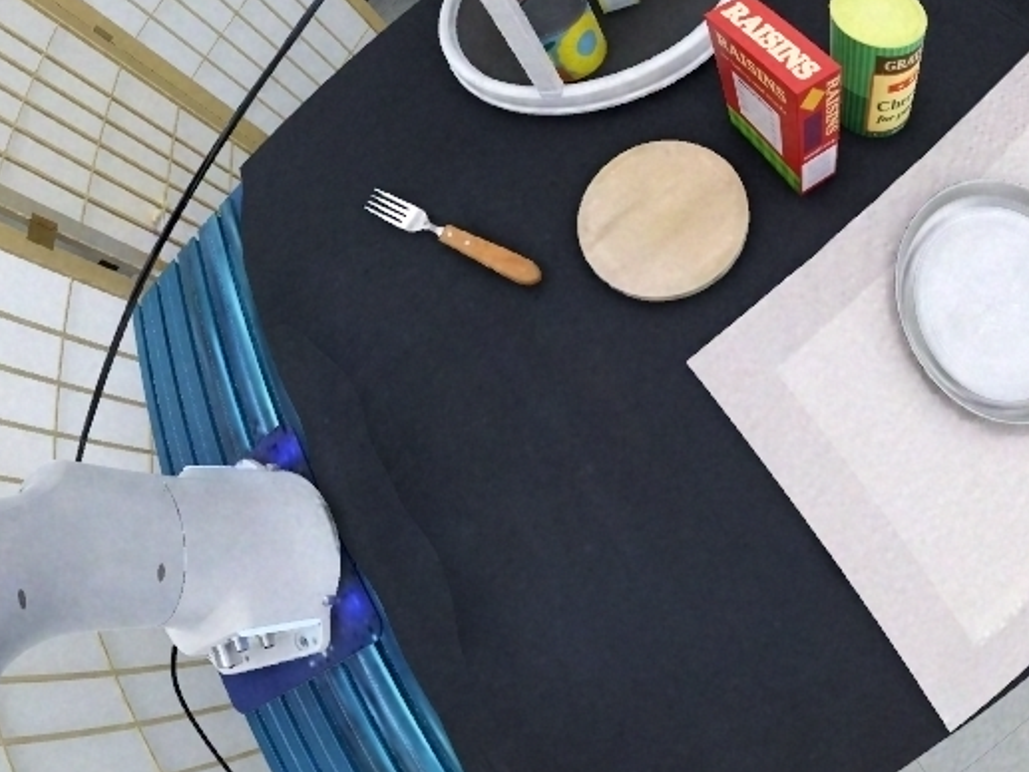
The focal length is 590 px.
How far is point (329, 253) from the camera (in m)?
0.533
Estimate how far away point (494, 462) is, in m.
0.412
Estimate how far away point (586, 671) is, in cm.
34.7
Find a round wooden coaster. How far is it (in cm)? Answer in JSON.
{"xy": [689, 217], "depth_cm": 39.5}
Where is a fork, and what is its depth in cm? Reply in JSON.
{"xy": [494, 255], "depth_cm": 44.6}
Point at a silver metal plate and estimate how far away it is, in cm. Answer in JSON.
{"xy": [1008, 319], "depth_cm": 29.7}
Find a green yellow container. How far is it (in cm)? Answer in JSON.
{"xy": [866, 48], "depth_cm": 28.7}
